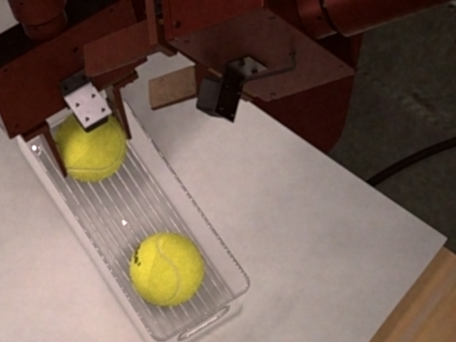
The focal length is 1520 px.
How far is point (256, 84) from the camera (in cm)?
107.7
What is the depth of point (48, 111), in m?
1.309
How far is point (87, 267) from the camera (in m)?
1.402
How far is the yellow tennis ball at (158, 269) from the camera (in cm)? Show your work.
Actual size ≈ 6.7 cm
Endpoints: (128, 269), (205, 269)
Apparent size = 205 - 128 = 77 px
Distance from the camera = focal length × actual size / apparent size = 1520 × 6.7 / 77 = 132.3 cm
